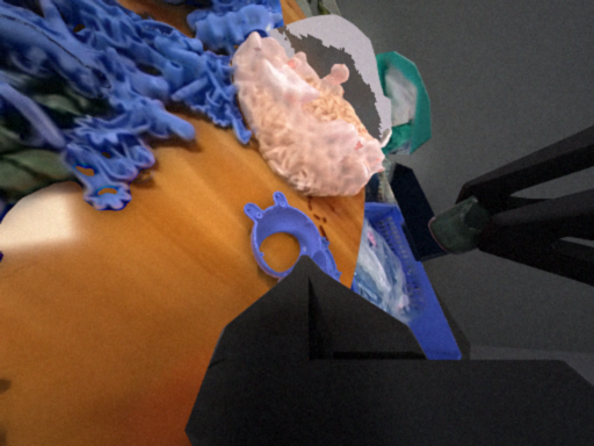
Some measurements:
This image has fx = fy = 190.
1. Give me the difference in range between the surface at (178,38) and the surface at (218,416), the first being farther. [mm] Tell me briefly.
The surface at (178,38) is farther by 126mm.
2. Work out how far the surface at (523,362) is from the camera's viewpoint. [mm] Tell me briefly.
The depth is 35mm.
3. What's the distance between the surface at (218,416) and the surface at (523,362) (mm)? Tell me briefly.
Best guess: 55mm.
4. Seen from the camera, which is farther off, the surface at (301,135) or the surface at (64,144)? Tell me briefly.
The surface at (301,135), I'd say.
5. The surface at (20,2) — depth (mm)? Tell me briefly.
The camera is 123mm from the surface at (20,2).
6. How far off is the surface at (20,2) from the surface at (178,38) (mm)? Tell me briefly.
Roughly 87mm.
